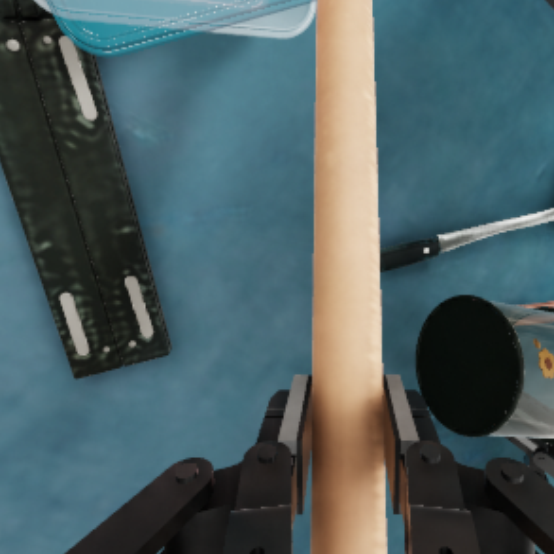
Does the wooden rolling pin near 345,121 or the black pen holder near 490,388 sit farther from the camera? Answer in a sentence.

When the wooden rolling pin near 345,121 and the black pen holder near 490,388 are compared by camera distance, the farther is the black pen holder.

The long black slab near 65,144 is how far from the camera? Give it in m. Answer in a sentence.

The distance between the lens and the long black slab near 65,144 is 0.255 m.

If I drew a straight line from the long black slab near 65,144 to the wooden rolling pin near 345,121, how long would it be? Give it in m. Answer in a sentence.

Taking depth into account, the long black slab near 65,144 and the wooden rolling pin near 345,121 are 0.190 m apart.

Estimate how far from the lens the spot at pixel 494,50 is. Give it in m. Answer in a sentence.

Relative to the camera, the spot at pixel 494,50 sits at a depth of 0.271 m.

